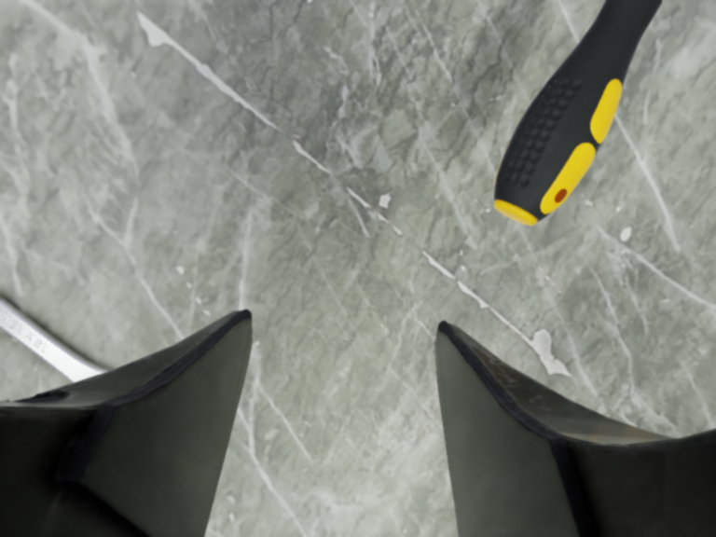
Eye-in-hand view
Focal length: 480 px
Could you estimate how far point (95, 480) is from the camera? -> 6.7 cm
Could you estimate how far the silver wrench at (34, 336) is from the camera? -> 28.6 cm
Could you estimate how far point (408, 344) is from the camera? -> 28.9 cm
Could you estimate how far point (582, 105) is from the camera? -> 17.7 cm
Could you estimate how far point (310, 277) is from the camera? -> 28.7 cm
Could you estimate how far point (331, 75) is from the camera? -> 27.7 cm
